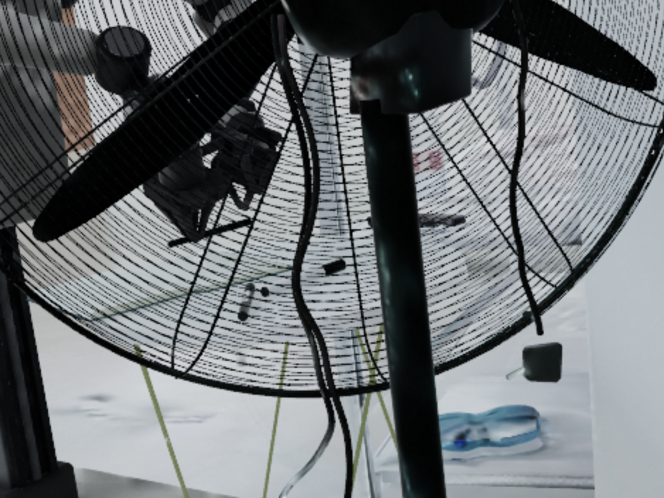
Question: What is the depth value of the point at [339, 13]? (in m) Digits only.
Answer: 0.83

Question: Which is more close to camera, the point at [575, 306] or the point at [508, 452]?
Answer: point at [508, 452]

Question: Compare the depth of the point at [506, 443] and the point at [408, 129]; which is closer to the camera?
Answer: point at [408, 129]

Question: Looking at this photo, what's the depth of the point at [61, 480]? (in m) Digits only.
Answer: 1.93

Question: Roughly how far is the point at [506, 443] from the point at [61, 480] in the actual scene? (in m) Digits only.
Answer: 0.79

Question: Please verify whether the lens is less than 1.6 meters from the point at [409, 43].
Answer: Yes.

